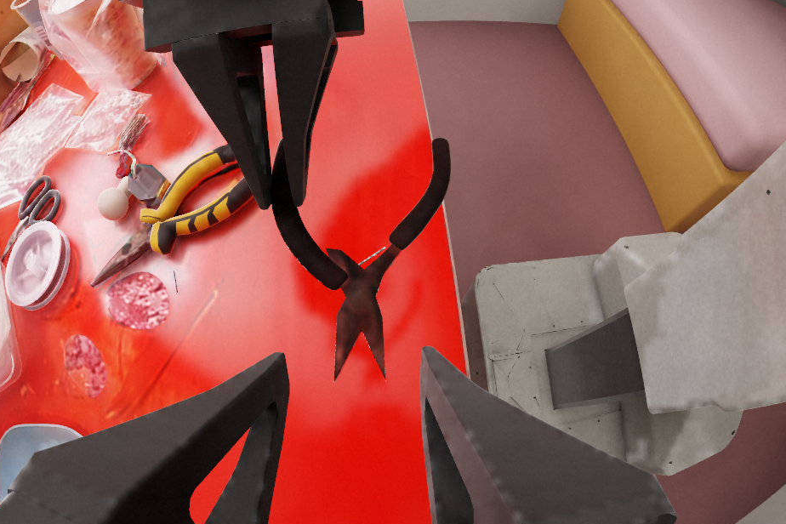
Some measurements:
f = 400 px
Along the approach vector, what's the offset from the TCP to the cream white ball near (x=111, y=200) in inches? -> 6.6
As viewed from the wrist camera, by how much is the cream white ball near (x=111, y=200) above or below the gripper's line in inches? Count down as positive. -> -0.2
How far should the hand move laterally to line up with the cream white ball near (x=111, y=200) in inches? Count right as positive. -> -8.2
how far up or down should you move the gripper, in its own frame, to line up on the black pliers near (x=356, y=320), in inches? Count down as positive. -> 0.4
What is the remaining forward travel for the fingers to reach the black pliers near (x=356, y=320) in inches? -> 1.7
